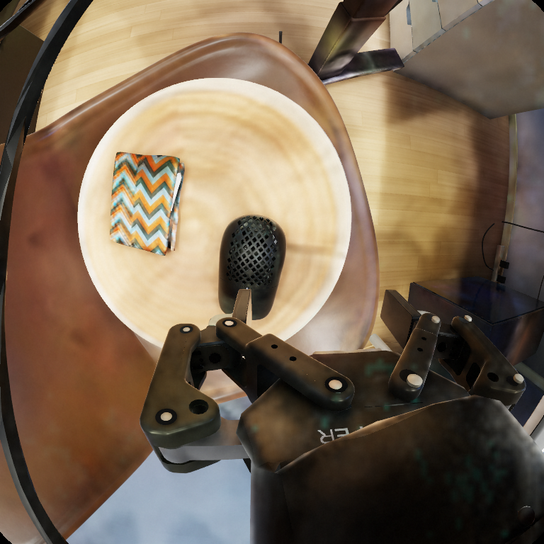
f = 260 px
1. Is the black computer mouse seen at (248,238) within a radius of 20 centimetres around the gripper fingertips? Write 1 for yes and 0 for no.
1
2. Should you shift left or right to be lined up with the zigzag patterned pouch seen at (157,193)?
left
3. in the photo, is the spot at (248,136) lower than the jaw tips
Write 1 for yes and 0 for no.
0
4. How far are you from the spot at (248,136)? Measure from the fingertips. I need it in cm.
roughly 16.8 centimetres
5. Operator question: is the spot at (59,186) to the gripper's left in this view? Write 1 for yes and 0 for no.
1
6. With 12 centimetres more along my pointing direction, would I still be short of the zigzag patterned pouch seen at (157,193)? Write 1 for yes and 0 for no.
0
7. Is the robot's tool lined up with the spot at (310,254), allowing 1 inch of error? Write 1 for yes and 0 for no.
1
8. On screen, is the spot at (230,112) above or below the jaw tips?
above
